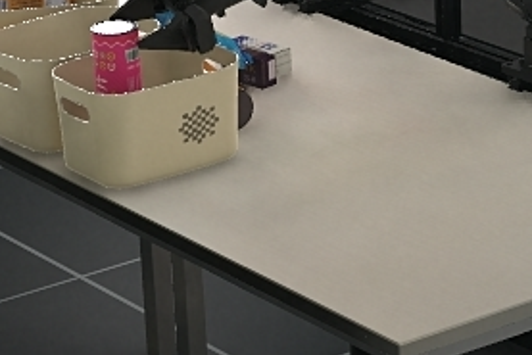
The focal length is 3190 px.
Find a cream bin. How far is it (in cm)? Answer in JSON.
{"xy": [150, 141], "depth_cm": 446.0}
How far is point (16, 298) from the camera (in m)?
6.087
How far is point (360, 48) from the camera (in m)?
4.988
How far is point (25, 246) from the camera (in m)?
6.332
